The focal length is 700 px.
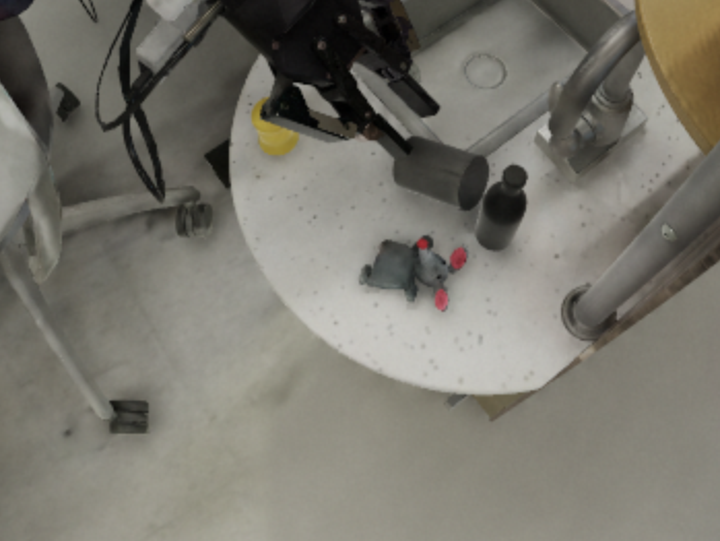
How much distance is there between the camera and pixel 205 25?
0.413 meters

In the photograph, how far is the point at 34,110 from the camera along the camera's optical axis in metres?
0.744

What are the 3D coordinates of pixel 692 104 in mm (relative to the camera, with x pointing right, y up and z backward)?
(160, 78, -302)

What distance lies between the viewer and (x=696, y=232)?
31.6cm

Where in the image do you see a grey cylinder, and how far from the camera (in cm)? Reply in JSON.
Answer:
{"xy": [413, 172], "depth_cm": 52.1}

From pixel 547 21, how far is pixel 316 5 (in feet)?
1.133

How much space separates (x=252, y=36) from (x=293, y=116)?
0.194ft

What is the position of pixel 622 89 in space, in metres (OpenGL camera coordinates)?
(0.195, 0.133, -0.481)

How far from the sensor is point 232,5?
409 millimetres

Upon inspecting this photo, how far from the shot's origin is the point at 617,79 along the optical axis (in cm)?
47.1

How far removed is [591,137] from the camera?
517mm

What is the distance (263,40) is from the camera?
16.74 inches

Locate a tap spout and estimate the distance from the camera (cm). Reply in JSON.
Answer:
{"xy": [599, 67], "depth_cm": 38.0}

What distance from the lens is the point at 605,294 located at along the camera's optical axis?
444mm
